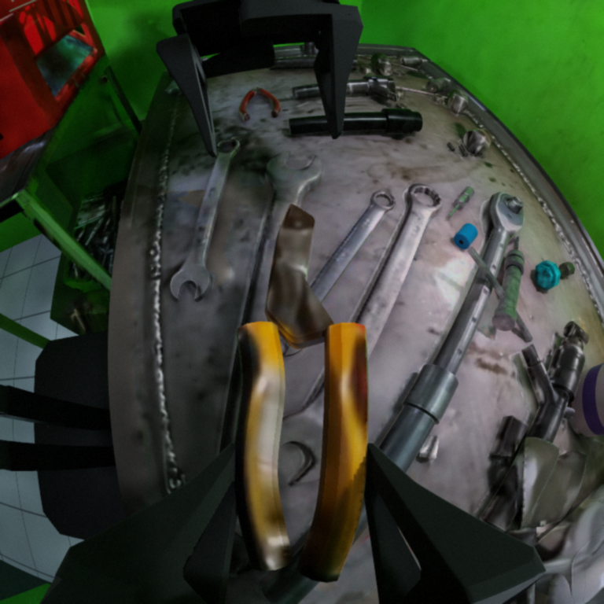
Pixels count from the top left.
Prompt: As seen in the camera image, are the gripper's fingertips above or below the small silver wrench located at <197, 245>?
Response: below

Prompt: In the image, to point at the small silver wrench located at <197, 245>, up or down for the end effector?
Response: up

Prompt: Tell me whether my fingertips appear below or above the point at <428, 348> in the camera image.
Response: below

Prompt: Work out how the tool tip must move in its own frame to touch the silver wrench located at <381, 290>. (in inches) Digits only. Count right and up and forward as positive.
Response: (2.4, 1.2, 5.1)

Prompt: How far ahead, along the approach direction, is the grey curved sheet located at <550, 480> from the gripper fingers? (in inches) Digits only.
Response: 0.5

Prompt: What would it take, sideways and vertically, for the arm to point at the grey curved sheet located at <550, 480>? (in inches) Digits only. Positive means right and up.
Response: (7.4, -3.3)

